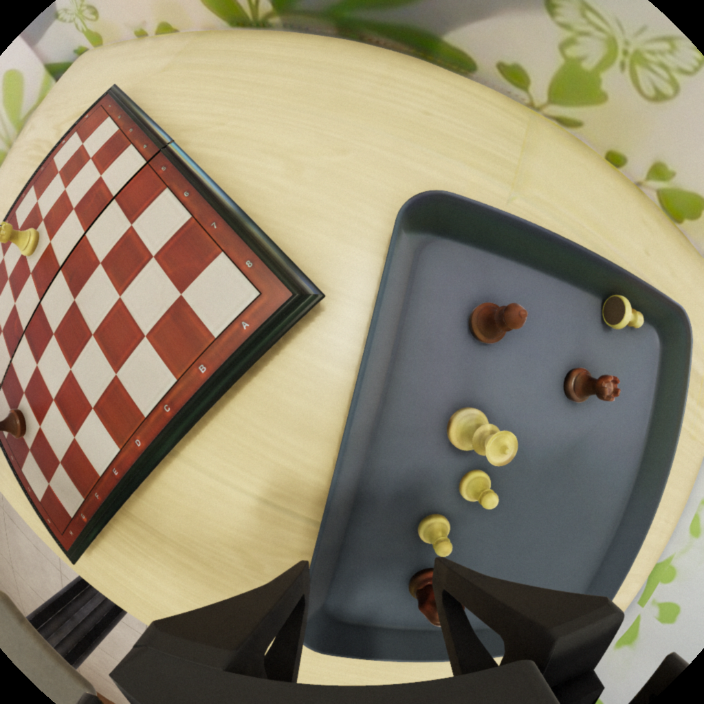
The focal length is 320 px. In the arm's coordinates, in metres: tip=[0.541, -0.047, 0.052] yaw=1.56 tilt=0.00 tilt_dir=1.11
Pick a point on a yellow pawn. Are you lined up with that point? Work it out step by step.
Yellow pawn: pixel (472, 489)
Going straight down, the gripper lands at: (363, 492)
Gap right in the picture ≈ 0.066 m
Gap up in the picture ≈ 0.004 m
Picture right, in the arm's axes = (cos(yaw), sin(yaw)) = (cos(1.56), sin(1.56)) = (0.011, 1.000)
Picture up, in the arm's axes = (-sin(yaw), cos(yaw)) = (-1.000, 0.011)
Move = gap right × picture right + gap up × picture up = 0.066 × (0.011, 1.000) + 0.004 × (-1.000, 0.011) = (-0.003, 0.066) m
Goal = tip + move = (0.541, -0.047) + (-0.003, 0.066) = (0.538, 0.019) m
Distance to move = √((-0.003)² + 0.066²) = 0.066 m
Lined up (within 0.02 m)? 0.066 ≥ 0.02, so no
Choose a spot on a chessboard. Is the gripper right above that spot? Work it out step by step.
Chessboard: pixel (95, 384)
Going straight down, the gripper lands at: (363, 492)
Gap right in the picture ≈ -0.178 m
Gap up in the picture ≈ 0.066 m
Picture right, in the arm's axes = (cos(yaw), sin(yaw)) = (cos(1.56), sin(1.56)) = (0.011, 1.000)
Picture up, in the arm's axes = (-sin(yaw), cos(yaw)) = (-1.000, 0.011)
Move = gap right × picture right + gap up × picture up = -0.178 × (0.011, 1.000) + 0.066 × (-1.000, 0.011) = (-0.068, -0.177) m
Goal = tip + move = (0.541, -0.047) + (-0.068, -0.177) = (0.473, -0.224) m
Distance to move = √((-0.068)² + (-0.177)²) = 0.190 m
Lined up (within 0.02 m)? 0.190 ≥ 0.02, so no
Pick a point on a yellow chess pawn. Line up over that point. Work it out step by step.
Yellow chess pawn: pixel (440, 527)
Going straight down, the gripper lands at: (363, 492)
Gap right in the picture ≈ 0.047 m
Gap up in the picture ≈ -0.022 m
Picture right, in the arm's axes = (cos(yaw), sin(yaw)) = (cos(1.56), sin(1.56)) = (0.011, 1.000)
Picture up, in the arm's axes = (-sin(yaw), cos(yaw)) = (-1.000, 0.011)
Move = gap right × picture right + gap up × picture up = 0.047 × (0.011, 1.000) + (-0.022) × (-1.000, 0.011) = (0.023, 0.047) m
Goal = tip + move = (0.541, -0.047) + (0.023, 0.047) = (0.564, 0.000) m
Distance to move = √(0.023² + 0.047²) = 0.052 m
Lined up before the move (within 0.02 m)? 0.052 ≥ 0.02, so no
